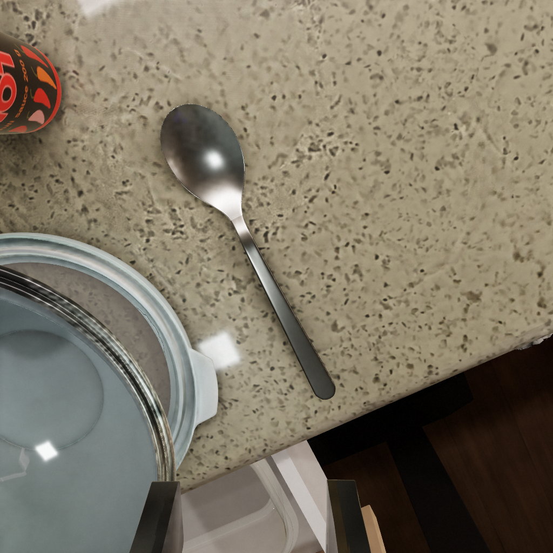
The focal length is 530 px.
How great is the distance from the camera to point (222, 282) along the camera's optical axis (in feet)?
1.017

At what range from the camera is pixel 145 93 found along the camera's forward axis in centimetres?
28.3

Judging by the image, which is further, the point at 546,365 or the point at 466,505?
the point at 466,505

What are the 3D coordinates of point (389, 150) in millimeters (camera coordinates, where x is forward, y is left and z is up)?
(293, -62, 69)

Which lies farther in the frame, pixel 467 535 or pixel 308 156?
pixel 467 535

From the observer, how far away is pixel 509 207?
0.991 ft

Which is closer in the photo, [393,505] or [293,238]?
[293,238]

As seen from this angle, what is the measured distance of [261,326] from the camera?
12.50 inches

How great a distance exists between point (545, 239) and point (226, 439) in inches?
8.86

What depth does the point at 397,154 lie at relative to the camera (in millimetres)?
293

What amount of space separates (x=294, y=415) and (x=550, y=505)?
4.383 feet

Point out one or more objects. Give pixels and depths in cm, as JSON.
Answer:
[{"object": "spoon", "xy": [214, 164], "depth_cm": 29.2}]

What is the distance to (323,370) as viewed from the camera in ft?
1.056

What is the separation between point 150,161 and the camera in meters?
0.292

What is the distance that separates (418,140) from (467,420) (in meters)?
1.159

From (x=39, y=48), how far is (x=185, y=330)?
0.170 m

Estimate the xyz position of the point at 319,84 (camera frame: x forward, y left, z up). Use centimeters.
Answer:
(28.4, -2.3, 10.2)

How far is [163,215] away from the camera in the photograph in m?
0.300
